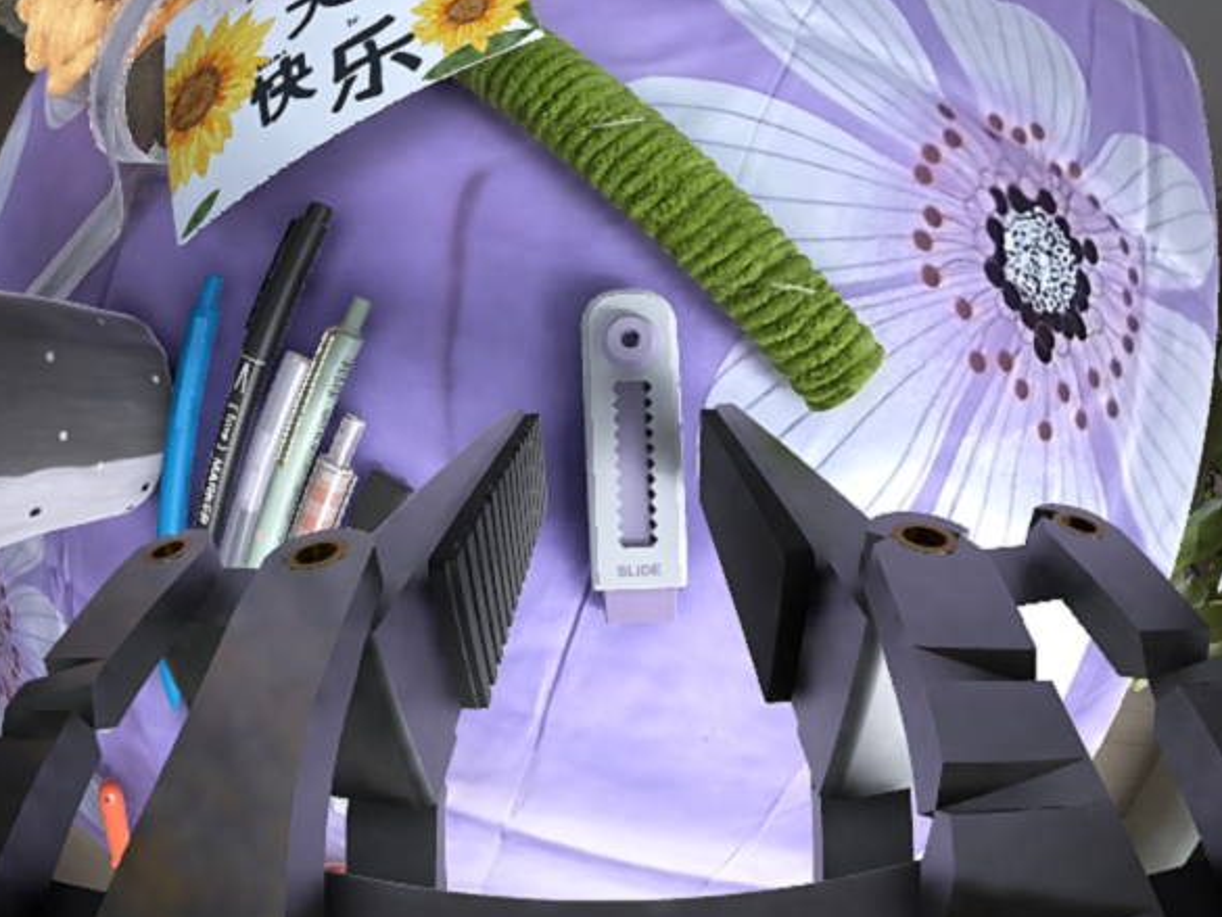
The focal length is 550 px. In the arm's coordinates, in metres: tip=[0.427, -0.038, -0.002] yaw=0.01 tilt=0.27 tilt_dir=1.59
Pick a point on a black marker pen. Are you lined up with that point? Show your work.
Black marker pen: at (260, 324)
Where the gripper would land: (622, 456)
Error right in the image: about -0.095 m
Error up in the image: about 0.039 m
Image right, in the arm's axes = (cos(yaw), sin(yaw)) = (cos(0.01), sin(0.01)) = (1.000, 0.010)
Image up, in the arm's axes = (-sin(yaw), cos(yaw)) = (-0.010, 1.000)
Move = error right * image right + error up * image up = -0.095 * (1.000, 0.010) + 0.039 * (-0.010, 1.000) = (-0.095, 0.038) m
Target = tip + move = (0.427, -0.038) + (-0.095, 0.038) = (0.332, 0.000) m
Length of the move = sqrt((-0.095)^2 + 0.038^2) = 0.102 m
Lined up (within 0.02 m)? 0.102 >= 0.02, so no
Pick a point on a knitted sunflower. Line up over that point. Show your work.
Knitted sunflower: at (266, 103)
Where the gripper would land: (622, 456)
Error right in the image: about -0.089 m
Error up in the image: about 0.098 m
Image right, in the arm's axes = (cos(yaw), sin(yaw)) = (cos(0.01), sin(0.01)) = (1.000, 0.010)
Image up, in the arm's axes = (-sin(yaw), cos(yaw)) = (-0.010, 1.000)
Move = error right * image right + error up * image up = -0.089 * (1.000, 0.010) + 0.098 * (-0.010, 1.000) = (-0.090, 0.097) m
Target = tip + move = (0.427, -0.038) + (-0.090, 0.097) = (0.337, 0.059) m
Length of the move = sqrt((-0.090)^2 + 0.097^2) = 0.132 m
Lined up before moving (within 0.02 m)? 0.132 >= 0.02, so no
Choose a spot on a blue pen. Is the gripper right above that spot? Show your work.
Blue pen: at (195, 383)
Where the gripper would land: (622, 456)
Error right in the image: about -0.124 m
Error up in the image: about 0.027 m
Image right, in the arm's axes = (cos(yaw), sin(yaw)) = (cos(0.01), sin(0.01)) = (1.000, 0.010)
Image up, in the arm's axes = (-sin(yaw), cos(yaw)) = (-0.010, 1.000)
Move = error right * image right + error up * image up = -0.124 * (1.000, 0.010) + 0.027 * (-0.010, 1.000) = (-0.124, 0.026) m
Target = tip + move = (0.427, -0.038) + (-0.124, 0.026) = (0.303, -0.012) m
Length of the move = sqrt((-0.124)^2 + 0.026^2) = 0.127 m
Lined up (within 0.02 m)? 0.127 >= 0.02, so no
